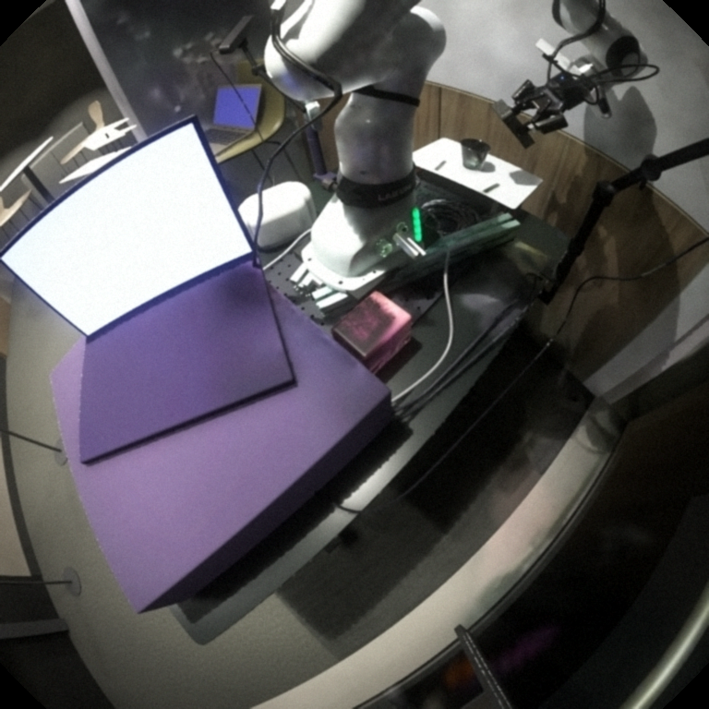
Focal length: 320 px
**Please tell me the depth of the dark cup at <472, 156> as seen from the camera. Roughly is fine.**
0.60 m.

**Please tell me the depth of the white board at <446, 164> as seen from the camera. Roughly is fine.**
0.65 m.

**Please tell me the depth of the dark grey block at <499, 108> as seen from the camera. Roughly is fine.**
0.45 m.

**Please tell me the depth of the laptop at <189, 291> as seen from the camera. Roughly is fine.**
0.44 m.

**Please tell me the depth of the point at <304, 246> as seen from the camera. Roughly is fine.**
0.56 m.

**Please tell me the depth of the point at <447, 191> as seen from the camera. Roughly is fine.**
0.67 m.

